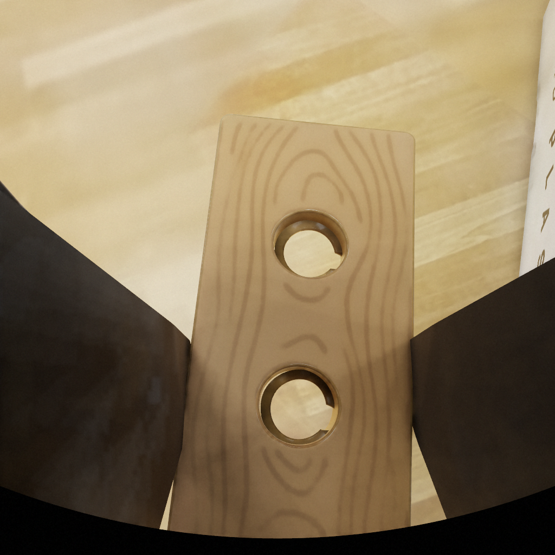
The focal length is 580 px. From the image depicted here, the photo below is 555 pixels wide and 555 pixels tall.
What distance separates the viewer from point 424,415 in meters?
0.097

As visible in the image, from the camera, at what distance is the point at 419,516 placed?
10.46 inches

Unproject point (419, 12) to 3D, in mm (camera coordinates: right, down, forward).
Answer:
(93, -174, 383)

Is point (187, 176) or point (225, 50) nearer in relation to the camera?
point (187, 176)

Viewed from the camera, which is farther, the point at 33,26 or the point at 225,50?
the point at 33,26

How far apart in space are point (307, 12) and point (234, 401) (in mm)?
354

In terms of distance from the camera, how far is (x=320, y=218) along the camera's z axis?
0.116 m

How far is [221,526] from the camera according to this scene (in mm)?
96

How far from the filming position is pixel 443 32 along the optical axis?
37.5 centimetres

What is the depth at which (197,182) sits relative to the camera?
0.348 metres

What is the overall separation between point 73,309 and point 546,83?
34.0 centimetres

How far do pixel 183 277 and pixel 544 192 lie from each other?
19.1 centimetres

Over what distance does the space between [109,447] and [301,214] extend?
65 millimetres

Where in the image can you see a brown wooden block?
(362,376)

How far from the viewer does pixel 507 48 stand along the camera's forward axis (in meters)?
0.365

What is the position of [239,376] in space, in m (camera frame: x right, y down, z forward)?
(-0.007, 0.018, 0.103)

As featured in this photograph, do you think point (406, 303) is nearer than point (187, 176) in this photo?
Yes

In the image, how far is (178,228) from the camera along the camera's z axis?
1.106 ft
